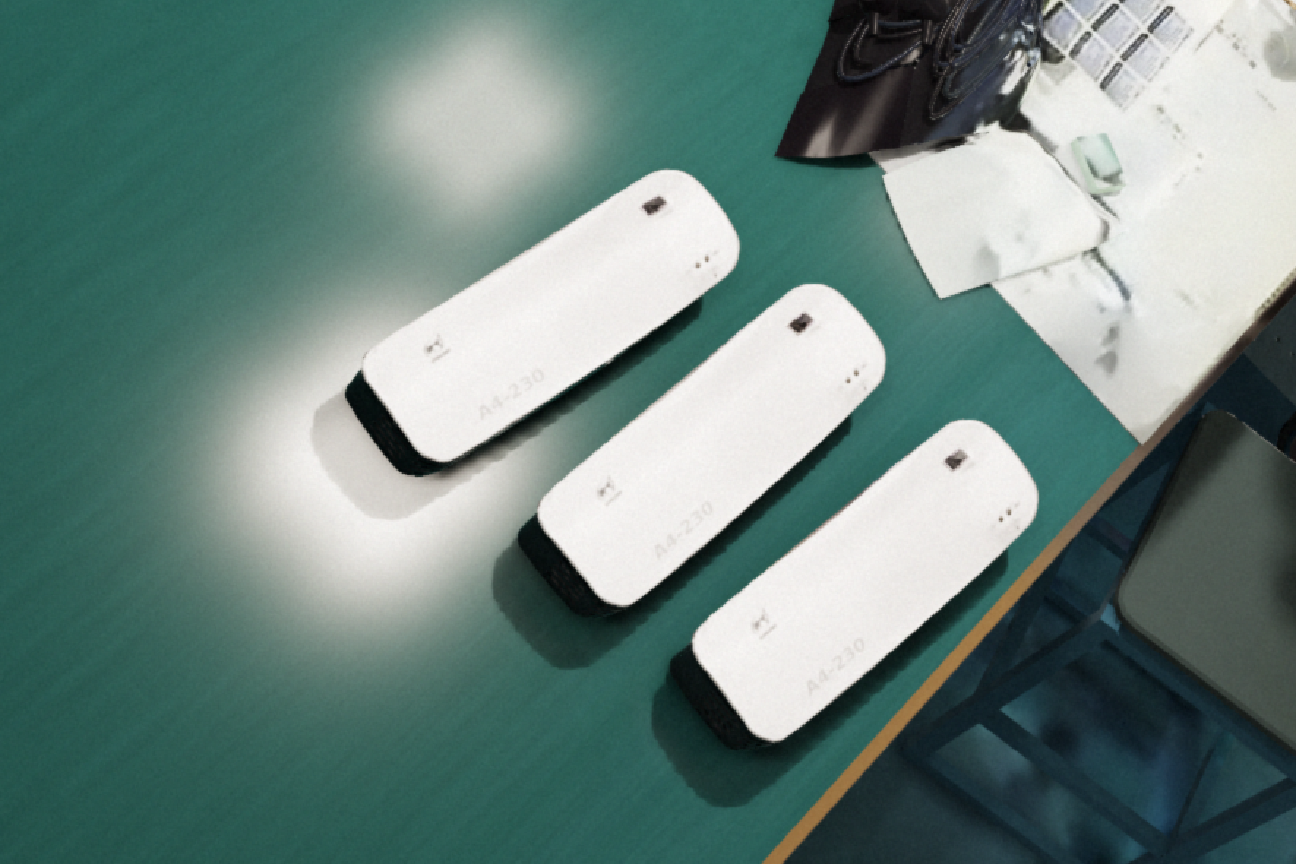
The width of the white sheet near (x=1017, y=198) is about 0.5 ft.
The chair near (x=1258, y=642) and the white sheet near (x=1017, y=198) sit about 2.0 ft from each other.
